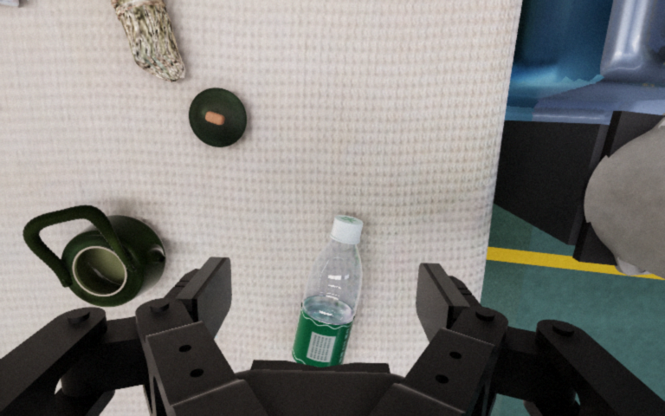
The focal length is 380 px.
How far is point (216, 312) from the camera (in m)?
0.132
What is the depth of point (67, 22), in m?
0.389
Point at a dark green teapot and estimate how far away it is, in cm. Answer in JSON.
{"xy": [100, 251], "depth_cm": 44.4}
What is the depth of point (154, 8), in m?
0.359
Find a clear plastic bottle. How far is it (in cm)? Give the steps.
Pixel: (319, 345)
Opposite edges: (303, 298), (356, 310)
Span in pixels = √((356 - 303)² + (310 - 298)²) = 54 px
Physical span ≈ 6.0 cm
Depth = focal length × physical span / span in pixels = 380 × 6.0 / 54 = 42.2 cm
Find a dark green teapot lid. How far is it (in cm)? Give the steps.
Pixel: (216, 117)
Opposite edges: (217, 87), (217, 147)
Span in pixels = 147 - 87 = 60 px
Physical span ≈ 6.1 cm
Depth = focal length × physical span / span in pixels = 380 × 6.1 / 60 = 38.6 cm
